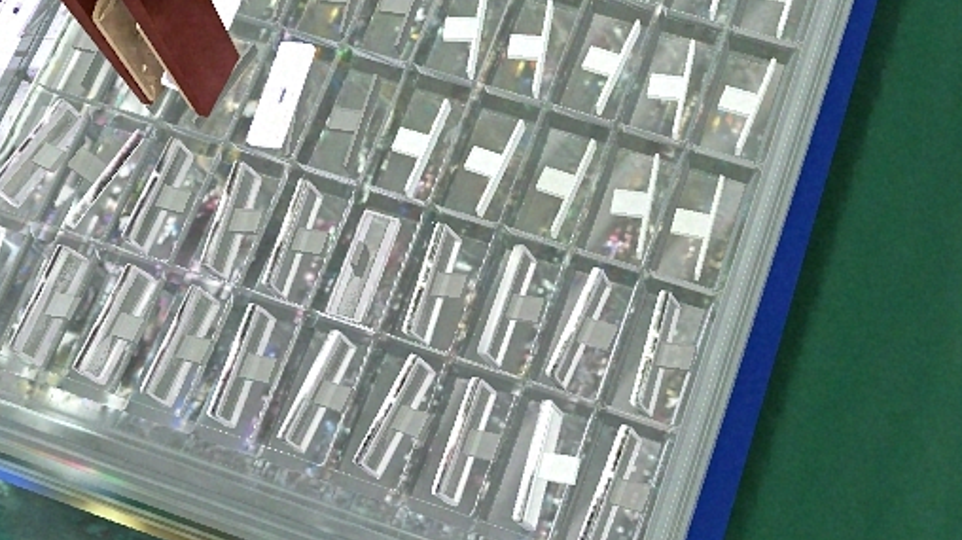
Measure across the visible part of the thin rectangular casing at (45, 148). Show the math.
True size ≈ 3.6 cm
Endpoints: (4, 198), (77, 110)
Apparent size = √((77 - 4)² + (198 - 110)²) = 114 px
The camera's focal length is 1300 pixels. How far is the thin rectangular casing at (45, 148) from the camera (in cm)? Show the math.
Depth = focal length × true size / apparent size = 1300 × 3.6 / 114 = 41.1 cm
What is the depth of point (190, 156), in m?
0.412
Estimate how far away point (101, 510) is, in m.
0.419
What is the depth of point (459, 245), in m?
0.398
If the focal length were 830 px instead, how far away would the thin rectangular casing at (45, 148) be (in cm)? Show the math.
Depth = focal length × true size / apparent size = 830 × 3.6 / 114 = 26.2 cm
